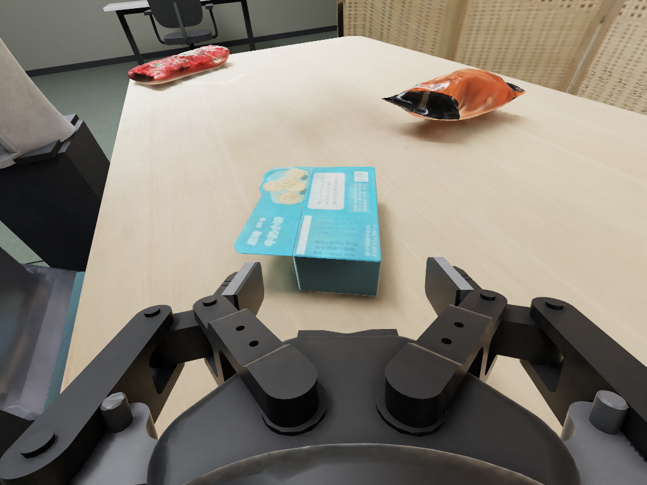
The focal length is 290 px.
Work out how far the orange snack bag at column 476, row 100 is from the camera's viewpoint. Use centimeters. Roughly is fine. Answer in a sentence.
The distance between the lens and the orange snack bag at column 476, row 100 is 37 centimetres.
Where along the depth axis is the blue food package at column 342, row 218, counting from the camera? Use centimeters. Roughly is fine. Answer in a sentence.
The camera's distance to the blue food package at column 342, row 218 comes out to 22 centimetres.
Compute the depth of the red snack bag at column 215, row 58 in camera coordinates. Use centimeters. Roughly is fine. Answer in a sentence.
The distance between the lens and the red snack bag at column 215, row 58 is 72 centimetres.
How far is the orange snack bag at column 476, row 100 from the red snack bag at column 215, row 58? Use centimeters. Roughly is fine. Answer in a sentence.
The distance of the orange snack bag at column 476, row 100 from the red snack bag at column 215, row 58 is about 64 centimetres.
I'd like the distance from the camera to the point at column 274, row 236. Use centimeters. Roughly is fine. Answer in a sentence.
The camera is separated from the point at column 274, row 236 by 21 centimetres.
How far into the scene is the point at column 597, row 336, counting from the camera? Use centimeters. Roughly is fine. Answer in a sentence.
The depth of the point at column 597, row 336 is 8 centimetres.
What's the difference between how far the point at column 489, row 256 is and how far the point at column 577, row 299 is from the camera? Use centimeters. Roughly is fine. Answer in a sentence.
Taking the point at column 577, row 299 as the reference, the point at column 489, row 256 is farther away by 3 centimetres.
